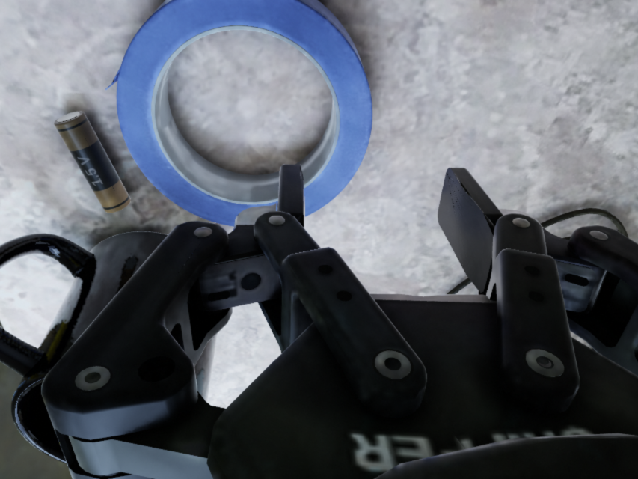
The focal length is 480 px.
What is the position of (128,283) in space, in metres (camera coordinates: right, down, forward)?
(-0.039, 0.009, 0.100)

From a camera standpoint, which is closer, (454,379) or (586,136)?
(454,379)

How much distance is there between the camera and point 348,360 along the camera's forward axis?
80mm

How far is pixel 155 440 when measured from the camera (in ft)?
0.259

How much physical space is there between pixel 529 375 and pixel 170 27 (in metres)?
0.173

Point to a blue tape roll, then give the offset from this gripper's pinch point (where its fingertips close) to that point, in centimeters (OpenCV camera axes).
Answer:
(158, 135), offset (-8.8, -2.7, 3.4)

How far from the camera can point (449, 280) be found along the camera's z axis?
302 mm

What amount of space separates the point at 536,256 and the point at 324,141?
0.144m

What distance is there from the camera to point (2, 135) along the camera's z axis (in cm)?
23.3

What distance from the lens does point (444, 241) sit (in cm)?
28.3

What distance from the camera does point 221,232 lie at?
0.391 ft

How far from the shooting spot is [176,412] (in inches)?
3.16

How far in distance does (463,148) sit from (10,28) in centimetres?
21.4

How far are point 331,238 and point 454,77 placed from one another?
10.7cm

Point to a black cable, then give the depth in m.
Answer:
[602, 212], 0.269 m

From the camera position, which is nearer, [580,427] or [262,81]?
[580,427]

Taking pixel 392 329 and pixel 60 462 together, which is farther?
pixel 60 462

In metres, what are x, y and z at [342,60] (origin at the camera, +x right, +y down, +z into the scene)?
(0.010, -0.072, 0.194)

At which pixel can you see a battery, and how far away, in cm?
(108, 189), 23.7 cm

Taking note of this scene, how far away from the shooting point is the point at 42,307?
0.982 feet
